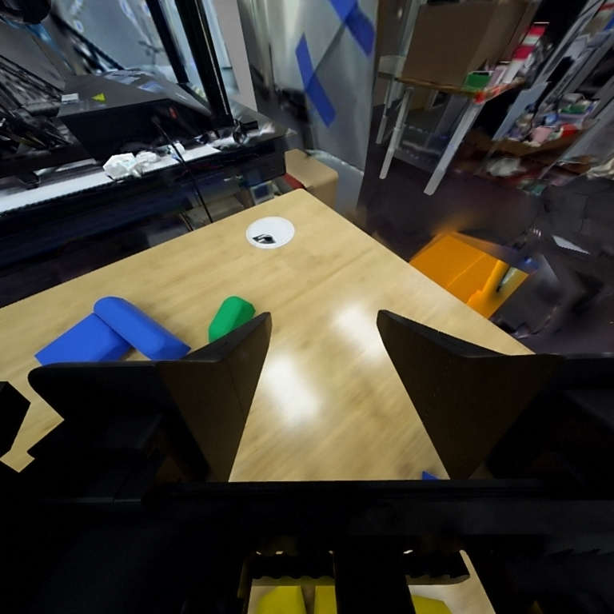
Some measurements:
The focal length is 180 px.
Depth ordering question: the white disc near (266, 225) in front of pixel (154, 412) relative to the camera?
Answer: No
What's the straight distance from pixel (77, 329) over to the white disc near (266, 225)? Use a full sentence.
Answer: A straight line from pixel (77, 329) to the white disc near (266, 225) would be 12 inches long.
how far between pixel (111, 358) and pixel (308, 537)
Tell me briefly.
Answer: Pixel (111, 358) and pixel (308, 537) sit about 12 inches from each other.
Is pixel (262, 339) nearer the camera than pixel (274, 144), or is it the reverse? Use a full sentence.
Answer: Between pixel (262, 339) and pixel (274, 144), the one that comes first in depth is pixel (262, 339).
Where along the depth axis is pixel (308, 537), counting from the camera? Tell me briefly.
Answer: The picture puts pixel (308, 537) at a depth of 1 inch.
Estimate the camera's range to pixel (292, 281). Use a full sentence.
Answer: In this image, the depth of pixel (292, 281) is roughly 11 inches.
